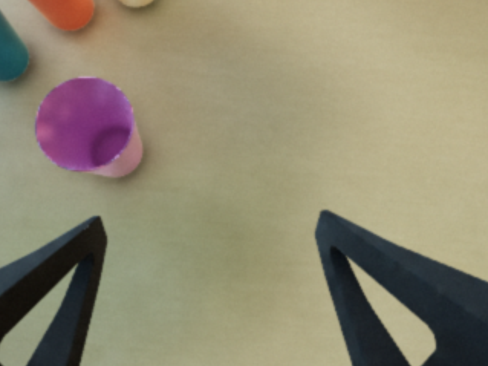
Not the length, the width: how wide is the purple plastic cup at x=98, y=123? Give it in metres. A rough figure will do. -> 0.08 m
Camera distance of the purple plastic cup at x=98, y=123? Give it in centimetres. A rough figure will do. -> 29 cm
